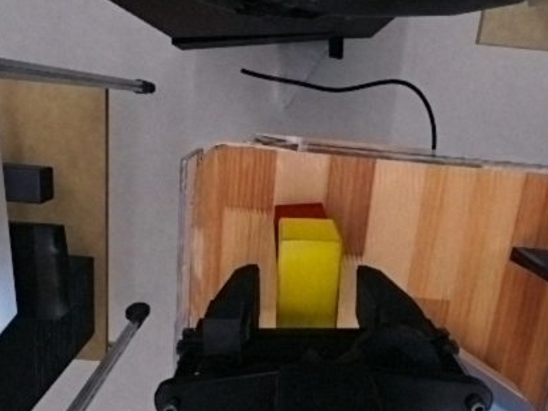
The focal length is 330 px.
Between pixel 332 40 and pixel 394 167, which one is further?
pixel 332 40

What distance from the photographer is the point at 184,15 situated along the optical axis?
45.4cm

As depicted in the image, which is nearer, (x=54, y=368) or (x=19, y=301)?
(x=19, y=301)

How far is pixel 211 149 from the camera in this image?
0.198m

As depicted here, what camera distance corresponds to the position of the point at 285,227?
0.535 feet

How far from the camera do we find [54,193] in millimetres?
596

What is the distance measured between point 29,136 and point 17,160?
0.049 m

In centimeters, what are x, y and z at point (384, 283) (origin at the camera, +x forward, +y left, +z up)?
(14.8, -4.8, -3.2)

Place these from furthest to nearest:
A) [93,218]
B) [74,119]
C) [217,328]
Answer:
[93,218] > [74,119] > [217,328]

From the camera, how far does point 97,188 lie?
59.1cm

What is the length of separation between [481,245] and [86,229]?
0.617 m

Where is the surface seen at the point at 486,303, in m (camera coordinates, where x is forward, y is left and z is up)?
(0.225, -0.139, -0.061)

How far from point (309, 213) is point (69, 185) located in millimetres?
556

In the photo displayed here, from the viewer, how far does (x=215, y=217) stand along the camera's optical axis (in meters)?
0.211

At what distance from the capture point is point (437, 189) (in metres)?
0.202

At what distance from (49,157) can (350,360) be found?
0.636 meters

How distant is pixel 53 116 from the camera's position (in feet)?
1.820
